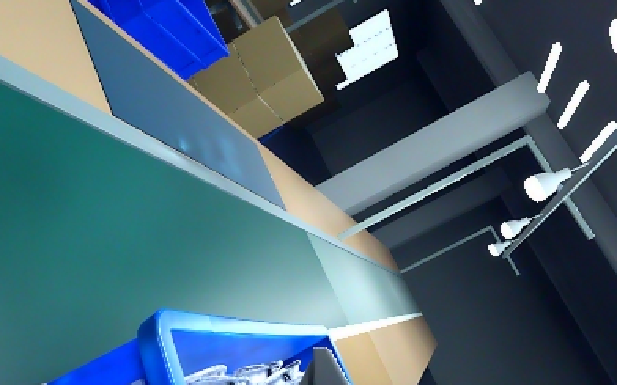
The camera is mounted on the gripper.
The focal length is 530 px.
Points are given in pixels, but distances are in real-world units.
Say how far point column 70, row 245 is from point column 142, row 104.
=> 56 cm
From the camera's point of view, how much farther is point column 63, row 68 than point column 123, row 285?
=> 16 cm
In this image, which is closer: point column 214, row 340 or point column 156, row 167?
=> Point column 214, row 340
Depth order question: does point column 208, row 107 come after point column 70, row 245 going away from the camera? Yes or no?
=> Yes
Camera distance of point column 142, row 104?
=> 120 cm
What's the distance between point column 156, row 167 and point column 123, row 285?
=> 38 cm
